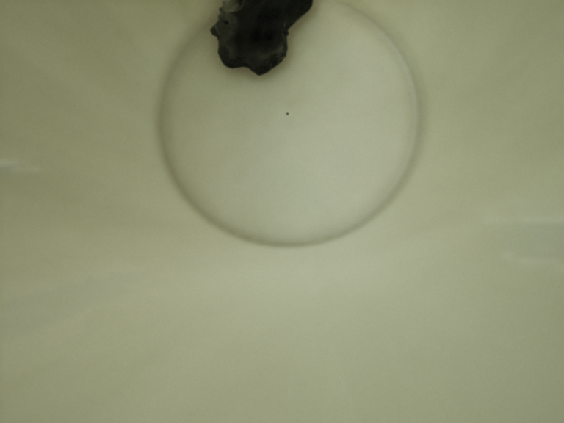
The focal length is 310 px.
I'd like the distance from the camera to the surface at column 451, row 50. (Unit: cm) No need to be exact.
I'd say 19 centimeters.
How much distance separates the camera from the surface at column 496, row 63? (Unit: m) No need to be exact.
About 0.16 meters from the camera.
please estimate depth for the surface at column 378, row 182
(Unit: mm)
Around 235 millimeters.
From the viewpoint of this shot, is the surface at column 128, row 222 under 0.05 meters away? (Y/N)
N
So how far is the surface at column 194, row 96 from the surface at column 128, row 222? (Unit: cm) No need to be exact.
Just about 15 centimeters.
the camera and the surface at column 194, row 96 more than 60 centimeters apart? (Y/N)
N
